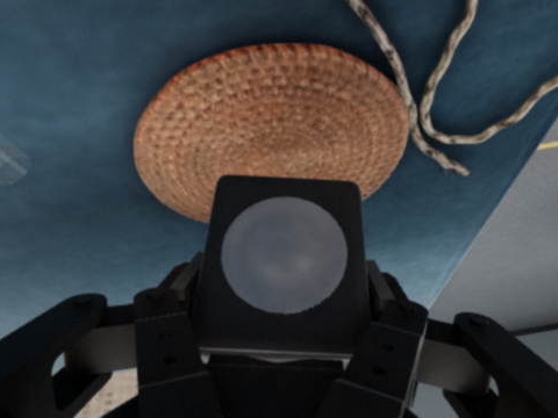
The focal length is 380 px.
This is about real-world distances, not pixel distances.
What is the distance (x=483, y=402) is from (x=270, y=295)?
2.60 inches

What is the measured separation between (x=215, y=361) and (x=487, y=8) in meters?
0.18

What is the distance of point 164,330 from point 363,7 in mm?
140

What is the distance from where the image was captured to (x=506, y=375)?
82mm

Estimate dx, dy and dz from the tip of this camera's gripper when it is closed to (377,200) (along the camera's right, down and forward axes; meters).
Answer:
(0.074, -0.036, 0.136)

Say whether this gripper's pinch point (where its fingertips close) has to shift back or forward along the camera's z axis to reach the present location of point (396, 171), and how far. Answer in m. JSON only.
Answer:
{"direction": "forward", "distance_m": 0.106}

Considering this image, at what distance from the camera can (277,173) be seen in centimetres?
23.6

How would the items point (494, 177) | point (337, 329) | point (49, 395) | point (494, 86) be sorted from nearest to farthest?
1. point (49, 395)
2. point (337, 329)
3. point (494, 86)
4. point (494, 177)

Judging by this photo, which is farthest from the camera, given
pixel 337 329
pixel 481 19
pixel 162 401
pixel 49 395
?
pixel 481 19

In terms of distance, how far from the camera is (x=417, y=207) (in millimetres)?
307

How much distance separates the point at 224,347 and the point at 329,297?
0.04 m

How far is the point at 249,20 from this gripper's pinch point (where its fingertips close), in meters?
0.11

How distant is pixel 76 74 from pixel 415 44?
6.11 inches

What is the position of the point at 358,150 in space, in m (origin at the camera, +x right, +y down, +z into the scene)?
(0.048, -0.035, 0.223)

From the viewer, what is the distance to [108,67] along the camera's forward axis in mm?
169

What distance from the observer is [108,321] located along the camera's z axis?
0.11 metres

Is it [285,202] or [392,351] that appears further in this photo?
[285,202]

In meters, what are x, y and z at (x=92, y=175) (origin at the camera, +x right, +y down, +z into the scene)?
(-0.110, -0.020, 0.228)

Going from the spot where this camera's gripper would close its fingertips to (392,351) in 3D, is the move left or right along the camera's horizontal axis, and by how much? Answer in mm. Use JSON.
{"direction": "right", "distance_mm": 22}

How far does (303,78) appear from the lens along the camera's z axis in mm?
175

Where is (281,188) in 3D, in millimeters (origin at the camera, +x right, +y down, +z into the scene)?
(1, -8, 140)

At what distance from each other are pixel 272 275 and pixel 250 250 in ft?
0.04

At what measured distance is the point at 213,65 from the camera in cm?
16.5

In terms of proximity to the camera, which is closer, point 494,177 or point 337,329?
point 337,329

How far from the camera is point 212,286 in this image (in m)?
0.12

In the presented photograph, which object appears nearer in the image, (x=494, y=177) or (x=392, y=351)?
(x=392, y=351)

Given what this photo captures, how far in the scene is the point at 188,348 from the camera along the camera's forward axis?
7.9 centimetres
